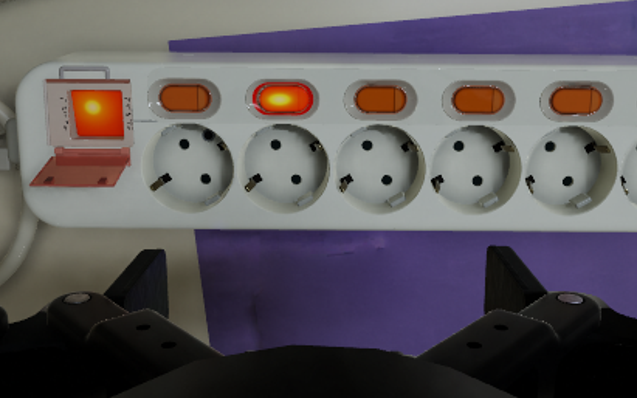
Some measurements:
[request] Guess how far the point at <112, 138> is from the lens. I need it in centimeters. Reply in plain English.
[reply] The range from the camera to the point at <112, 138> is 30.4 cm.
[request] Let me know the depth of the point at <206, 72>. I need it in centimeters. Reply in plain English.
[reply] Measured from the camera, the point at <206, 72> is 29.2 cm away.
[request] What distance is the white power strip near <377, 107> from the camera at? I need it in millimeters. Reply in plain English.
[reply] The depth of the white power strip near <377, 107> is 294 mm.
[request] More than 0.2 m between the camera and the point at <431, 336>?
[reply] Yes.
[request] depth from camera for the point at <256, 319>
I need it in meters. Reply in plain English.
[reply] Measured from the camera, the point at <256, 319> is 0.363 m away.
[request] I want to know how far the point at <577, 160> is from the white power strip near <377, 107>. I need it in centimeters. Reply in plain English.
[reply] Measured in 3D, the distance from the point at <577, 160> to the white power strip near <377, 107> is 9.8 cm.
